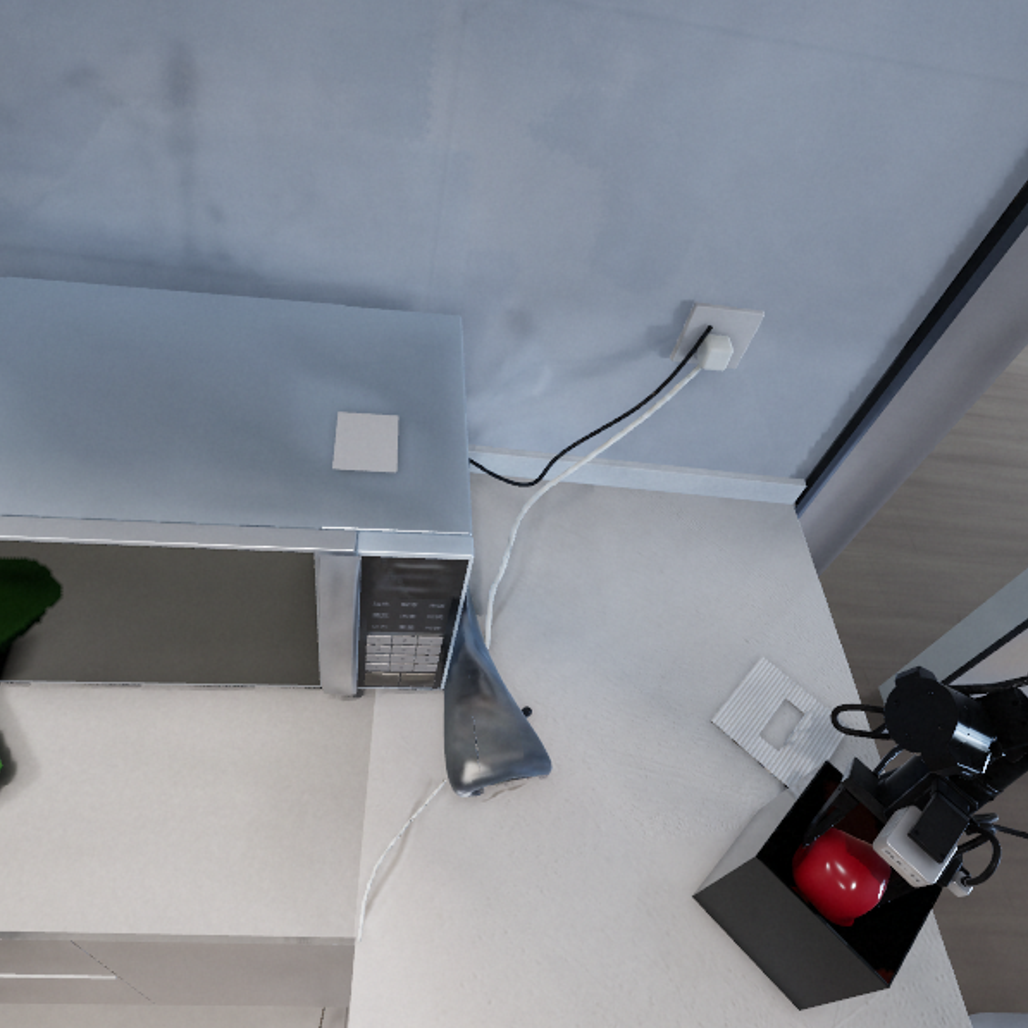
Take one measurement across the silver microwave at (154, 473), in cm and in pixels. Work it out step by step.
Actual size ≈ 41.1 cm
Endpoints: (146, 685), (161, 289)
Size in pixels = √((161 - 146)² + (685 - 289)²) = 396 px
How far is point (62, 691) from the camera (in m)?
0.807
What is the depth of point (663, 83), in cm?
70.0
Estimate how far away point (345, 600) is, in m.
0.654
